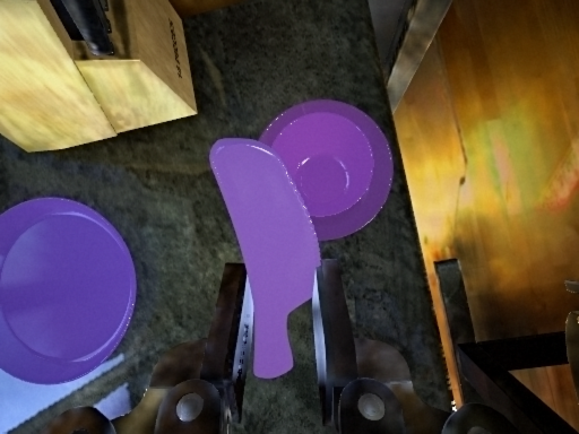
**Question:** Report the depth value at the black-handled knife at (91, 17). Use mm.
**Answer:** 195 mm

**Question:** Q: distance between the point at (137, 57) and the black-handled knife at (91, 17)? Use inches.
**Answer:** 1.8 in

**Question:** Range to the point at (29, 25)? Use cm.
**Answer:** 18.5 cm

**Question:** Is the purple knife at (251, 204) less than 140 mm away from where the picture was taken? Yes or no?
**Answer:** Yes

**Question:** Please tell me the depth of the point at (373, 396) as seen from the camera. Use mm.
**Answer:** 66 mm

